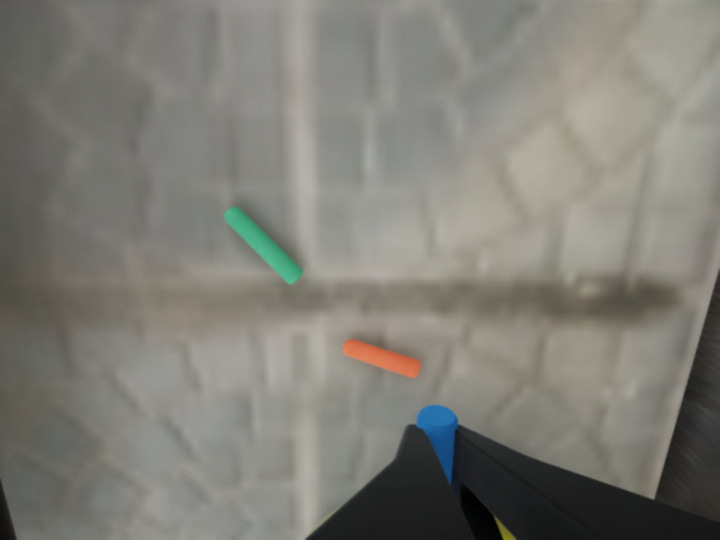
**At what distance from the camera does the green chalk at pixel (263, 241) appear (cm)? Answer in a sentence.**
Along the camera's viewing axis, the green chalk at pixel (263, 241) is 20.8 cm out.

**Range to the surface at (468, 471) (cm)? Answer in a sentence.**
From the lens, the surface at (468, 471) is about 9.2 cm away.

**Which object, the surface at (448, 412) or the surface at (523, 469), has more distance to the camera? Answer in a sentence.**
In this photo, of the surface at (448, 412) and the surface at (523, 469), the more distant one is the surface at (448, 412).

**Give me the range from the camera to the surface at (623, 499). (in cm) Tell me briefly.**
The depth of the surface at (623, 499) is 5.7 cm.

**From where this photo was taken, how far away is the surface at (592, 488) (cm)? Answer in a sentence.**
Seen from the camera, the surface at (592, 488) lies at a depth of 6.1 cm.

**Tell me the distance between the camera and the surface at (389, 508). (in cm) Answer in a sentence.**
The distance from the camera to the surface at (389, 508) is 5.4 cm.

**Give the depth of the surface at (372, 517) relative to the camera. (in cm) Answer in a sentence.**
Measured from the camera, the surface at (372, 517) is 5.1 cm away.

